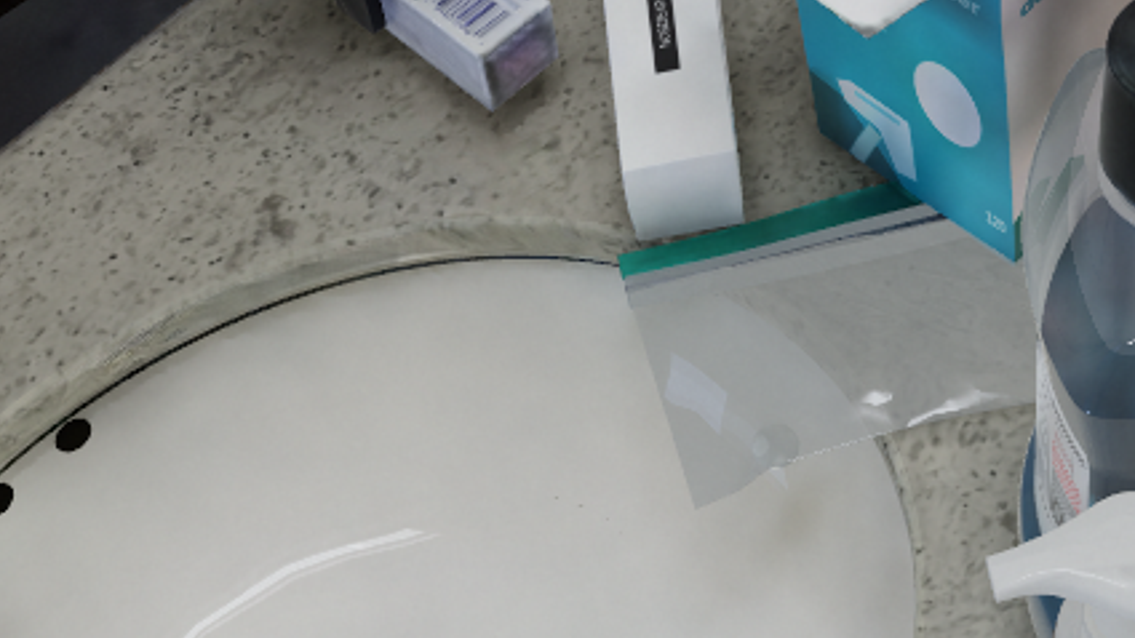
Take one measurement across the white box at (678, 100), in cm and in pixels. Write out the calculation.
True size ≈ 4.1 cm
Endpoints: (614, 108), (731, 94)
Size in the image = √((731 − 614)² + (108 − 94)²) = 118 px
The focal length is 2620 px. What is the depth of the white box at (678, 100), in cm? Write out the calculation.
Distance = focal length × true size / size in the image = 2620 × 4.1 / 118 = 91.0 cm
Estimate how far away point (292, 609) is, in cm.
101.0
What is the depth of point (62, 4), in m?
2.110
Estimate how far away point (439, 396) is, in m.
1.014
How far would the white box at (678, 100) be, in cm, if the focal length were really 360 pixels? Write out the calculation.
Distance = focal length × true size / size in the image = 360 × 4.1 / 118 = 12.5 cm
